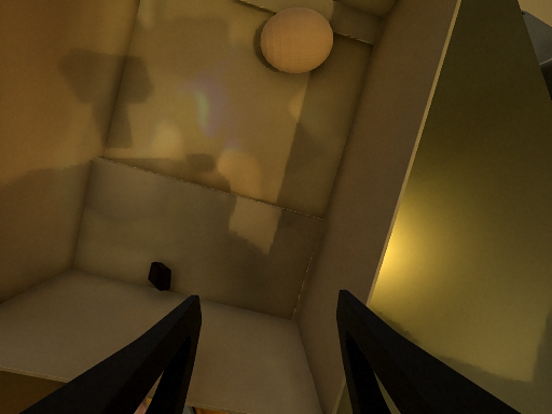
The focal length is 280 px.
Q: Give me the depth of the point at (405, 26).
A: ~188 mm
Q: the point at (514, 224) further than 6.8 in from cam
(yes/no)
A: yes
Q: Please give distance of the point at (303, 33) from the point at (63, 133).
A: ~187 mm
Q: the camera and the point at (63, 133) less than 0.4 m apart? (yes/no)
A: yes
